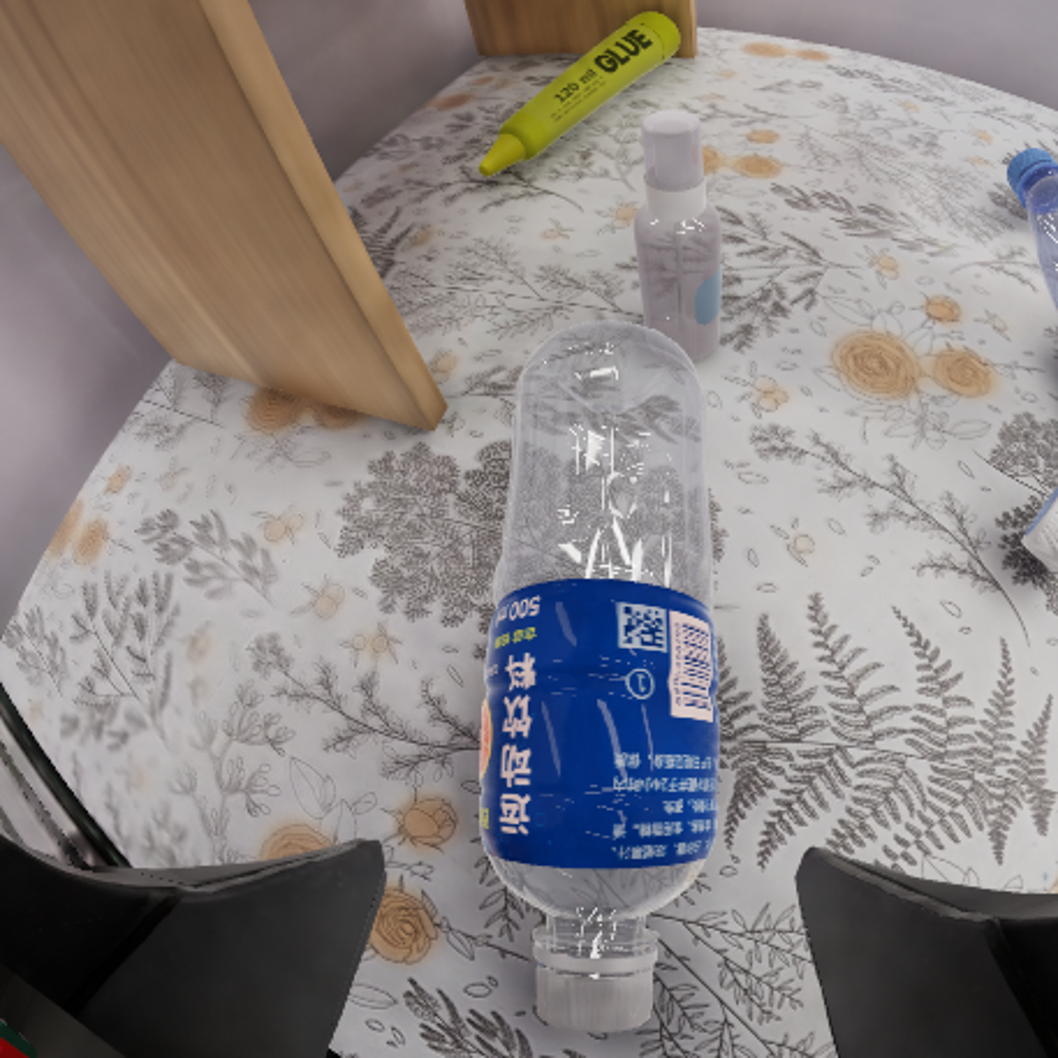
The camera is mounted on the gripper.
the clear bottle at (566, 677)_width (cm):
5.9
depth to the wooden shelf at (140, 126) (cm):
13.5
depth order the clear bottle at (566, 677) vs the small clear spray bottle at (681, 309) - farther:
small clear spray bottle
